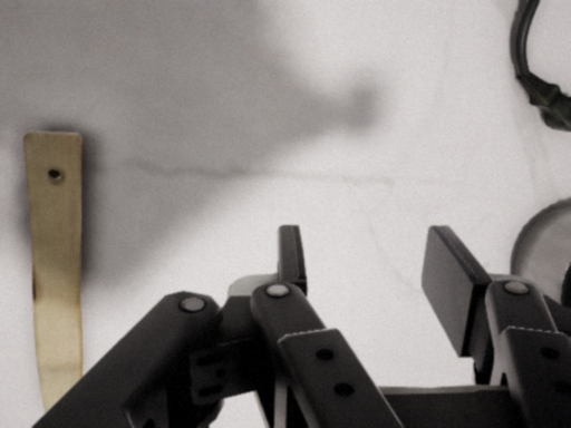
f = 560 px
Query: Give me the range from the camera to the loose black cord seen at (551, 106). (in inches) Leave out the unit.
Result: 13
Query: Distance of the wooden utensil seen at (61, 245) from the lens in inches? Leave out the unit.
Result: 10
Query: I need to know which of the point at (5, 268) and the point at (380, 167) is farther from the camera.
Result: point at (380, 167)
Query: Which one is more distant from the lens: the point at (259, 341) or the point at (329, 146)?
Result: point at (329, 146)
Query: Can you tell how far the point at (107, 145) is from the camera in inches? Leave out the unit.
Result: 10
